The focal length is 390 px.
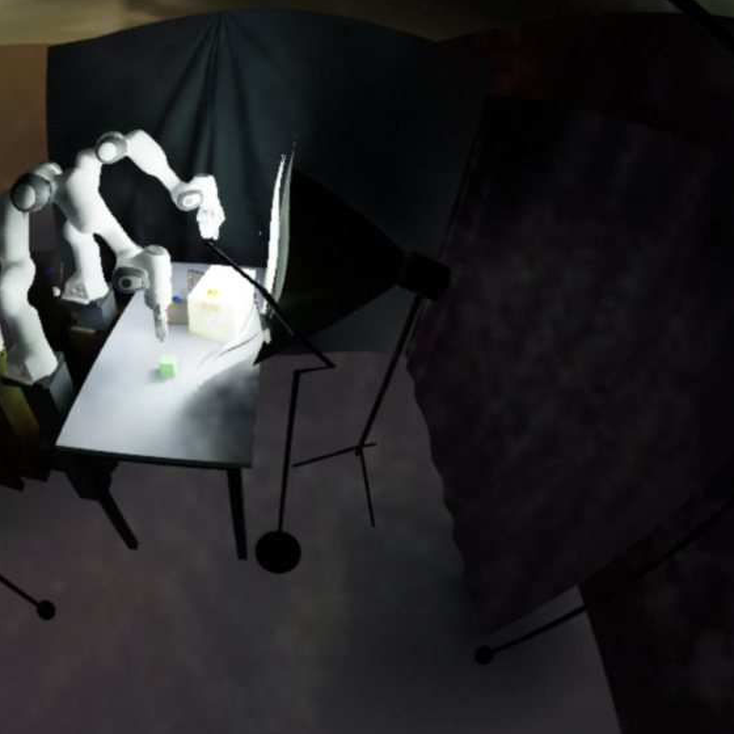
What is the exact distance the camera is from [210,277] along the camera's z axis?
1405mm

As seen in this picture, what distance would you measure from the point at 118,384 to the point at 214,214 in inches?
30.78

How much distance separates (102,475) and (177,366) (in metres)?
0.783

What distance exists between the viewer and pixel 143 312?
55.58 inches

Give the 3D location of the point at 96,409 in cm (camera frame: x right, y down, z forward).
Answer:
(-82.9, 12.9, 100.9)

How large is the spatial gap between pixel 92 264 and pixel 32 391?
57.8 centimetres

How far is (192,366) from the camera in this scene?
1249mm

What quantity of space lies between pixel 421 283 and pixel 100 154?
1.196m

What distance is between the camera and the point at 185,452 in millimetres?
990

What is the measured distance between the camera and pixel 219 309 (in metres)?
1.283

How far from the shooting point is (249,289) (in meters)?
1.460

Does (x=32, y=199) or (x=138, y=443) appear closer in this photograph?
(x=32, y=199)

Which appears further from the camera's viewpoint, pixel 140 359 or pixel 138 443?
pixel 140 359

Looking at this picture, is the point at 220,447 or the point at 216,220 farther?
the point at 216,220

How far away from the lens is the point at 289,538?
5.233ft

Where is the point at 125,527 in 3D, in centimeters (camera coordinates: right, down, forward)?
(-94.1, 62.7, 125.1)

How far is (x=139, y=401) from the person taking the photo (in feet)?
3.539

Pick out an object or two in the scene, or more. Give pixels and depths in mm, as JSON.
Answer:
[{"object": "cabinet", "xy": [219, 321], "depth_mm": 1326}]
